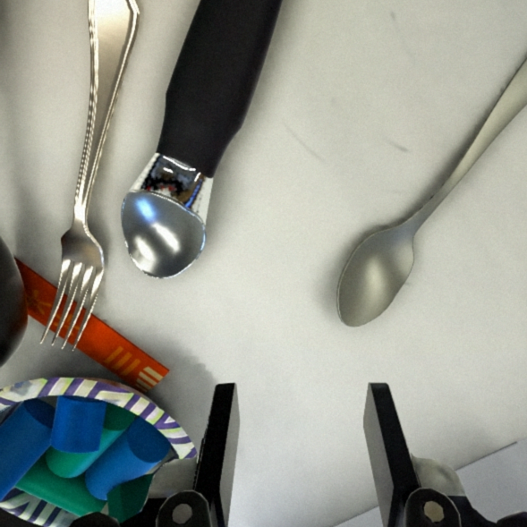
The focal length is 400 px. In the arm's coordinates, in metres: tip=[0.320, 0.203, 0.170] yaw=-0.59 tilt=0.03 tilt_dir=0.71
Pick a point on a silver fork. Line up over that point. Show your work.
Silver fork: pixel (112, 51)
Spot straight below the gripper: (293, 262)
Error right in the picture ≈ -0.086 m
Error up in the picture ≈ 0.111 m
Picture right, in the arm's axes = (cos(yaw), sin(yaw)) = (cos(-0.59), sin(-0.59)) = (0.831, -0.556)
Picture up, in the arm's axes = (-sin(yaw), cos(yaw)) = (0.556, 0.831)
Move = error right * picture right + error up * picture up = -0.086 * (0.831, -0.556) + 0.111 * (0.556, 0.831) = (-0.010, 0.140) m
Goal = tip + move = (0.320, 0.203) + (-0.010, 0.140) = (0.310, 0.343) m
Length of the move = sqrt((-0.010)^2 + 0.140^2) = 0.140 m
Lined up before the move (within 0.02 m)? 0.140 >= 0.02, so no
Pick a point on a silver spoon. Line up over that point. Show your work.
Silver spoon: pixel (355, 296)
Spot straight below the gripper: (293, 262)
Error right in the picture ≈ 0.035 m
Error up in the picture ≈ -0.015 m
Picture right, in the arm's axes = (cos(yaw), sin(yaw)) = (cos(-0.59), sin(-0.59)) = (0.831, -0.556)
Picture up, in the arm's axes = (-sin(yaw), cos(yaw)) = (0.556, 0.831)
Move = error right * picture right + error up * picture up = 0.035 * (0.831, -0.556) + (-0.015) * (0.556, 0.831) = (0.021, -0.032) m
Goal = tip + move = (0.320, 0.203) + (0.021, -0.032) = (0.341, 0.171) m
Length of the move = sqrt(0.021^2 + (-0.032)^2) = 0.038 m
Lined up before the move (within 0.02 m)? 0.038 >= 0.02, so no
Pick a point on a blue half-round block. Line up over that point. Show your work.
Blue half-round block: pixel (84, 421)
Spot straight below the gripper: (293, 262)
Error right in the picture ≈ -0.120 m
Error up in the picture ≈ -0.079 m
Picture right, in the arm's axes = (cos(yaw), sin(yaw)) = (cos(-0.59), sin(-0.59)) = (0.831, -0.556)
Picture up, in the arm's axes = (-sin(yaw), cos(yaw)) = (0.556, 0.831)
Move = error right * picture right + error up * picture up = -0.120 * (0.831, -0.556) + (-0.079) * (0.556, 0.831) = (-0.144, 0.001) m
Goal = tip + move = (0.320, 0.203) + (-0.144, 0.001) = (0.176, 0.204) m
Length of the move = sqrt((-0.144)^2 + 0.001^2) = 0.144 m
Lined up before the move (within 0.02 m)? 0.144 >= 0.02, so no
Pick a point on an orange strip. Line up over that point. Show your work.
Orange strip: pixel (137, 363)
Spot straight below the gripper: (293, 262)
Error right in the picture ≈ -0.101 m
Error up in the picture ≈ -0.070 m
Picture right, in the arm's axes = (cos(yaw), sin(yaw)) = (cos(-0.59), sin(-0.59)) = (0.831, -0.556)
Picture up, in the arm's axes = (-sin(yaw), cos(yaw)) = (0.556, 0.831)
Move = error right * picture right + error up * picture up = -0.101 * (0.831, -0.556) + (-0.070) * (0.556, 0.831) = (-0.123, -0.002) m
Goal = tip + move = (0.320, 0.203) + (-0.123, -0.002) = (0.197, 0.201) m
Length of the move = sqrt((-0.123)^2 + (-0.002)^2) = 0.123 m
Lined up before the move (within 0.02 m)? 0.123 >= 0.02, so no
